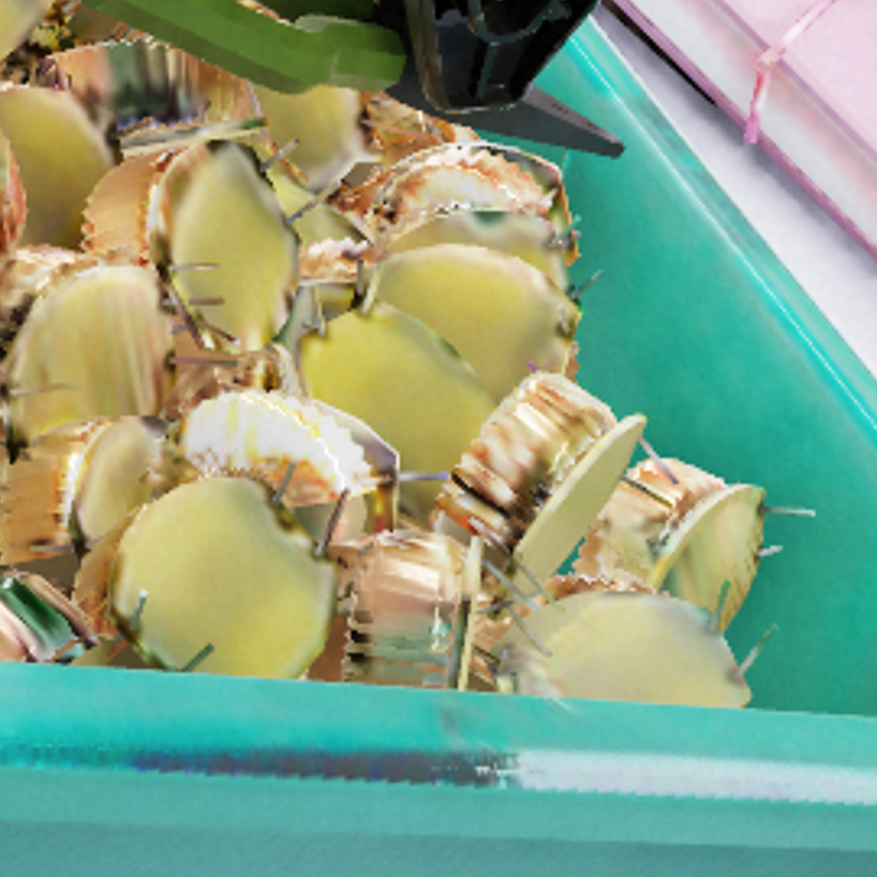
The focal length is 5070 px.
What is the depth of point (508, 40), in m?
0.67
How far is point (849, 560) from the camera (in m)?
0.75
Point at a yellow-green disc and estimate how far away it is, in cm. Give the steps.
Position in the image: (183, 219)
Edge pixels: (155, 149), (291, 309)
Span in the image = √((291 − 155)² + (309 − 149)²) = 210 px
Actual span ≈ 3.0 cm
Depth = focal length × actual span ÷ span in the image = 5070 × 3.0 ÷ 210 = 72.4 cm
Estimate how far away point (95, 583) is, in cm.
62.5
